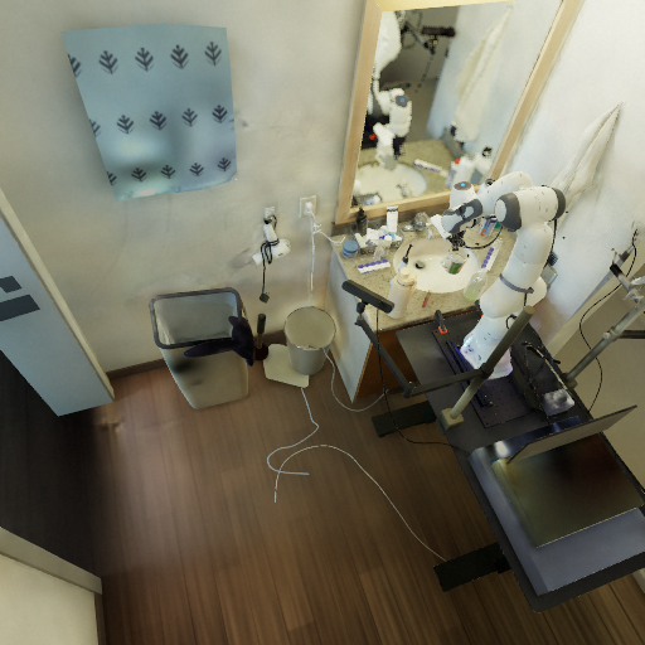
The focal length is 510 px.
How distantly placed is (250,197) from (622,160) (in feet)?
4.612

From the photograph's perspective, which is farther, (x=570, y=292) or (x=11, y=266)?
(x=570, y=292)

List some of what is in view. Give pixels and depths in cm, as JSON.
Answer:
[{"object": "white waste bin", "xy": [310, 333], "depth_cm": 292.5}, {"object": "tall open bin", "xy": [207, 324], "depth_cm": 260.0}, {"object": "white towel", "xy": [586, 151], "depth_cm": 188.9}]

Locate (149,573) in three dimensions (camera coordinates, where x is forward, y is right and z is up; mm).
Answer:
(2280, -778, -1129)

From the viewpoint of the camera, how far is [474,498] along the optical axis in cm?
258.7

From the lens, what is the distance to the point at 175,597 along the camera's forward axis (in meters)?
2.236

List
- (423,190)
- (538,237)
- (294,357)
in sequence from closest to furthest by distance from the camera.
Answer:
(538,237) < (423,190) < (294,357)

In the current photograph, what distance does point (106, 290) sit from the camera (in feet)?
7.330

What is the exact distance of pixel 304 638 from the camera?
2.189 meters

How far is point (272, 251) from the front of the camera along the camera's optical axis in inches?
90.22

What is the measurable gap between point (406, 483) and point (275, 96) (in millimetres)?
1911

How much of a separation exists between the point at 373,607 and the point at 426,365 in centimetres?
114.0

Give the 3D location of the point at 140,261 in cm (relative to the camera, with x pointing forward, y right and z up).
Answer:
(216.1, -77.5, 26.0)

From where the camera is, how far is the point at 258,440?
8.757ft

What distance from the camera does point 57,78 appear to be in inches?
57.86

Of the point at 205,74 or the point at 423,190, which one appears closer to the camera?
the point at 205,74

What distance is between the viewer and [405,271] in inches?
77.88

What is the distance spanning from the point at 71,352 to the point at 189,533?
3.283 ft
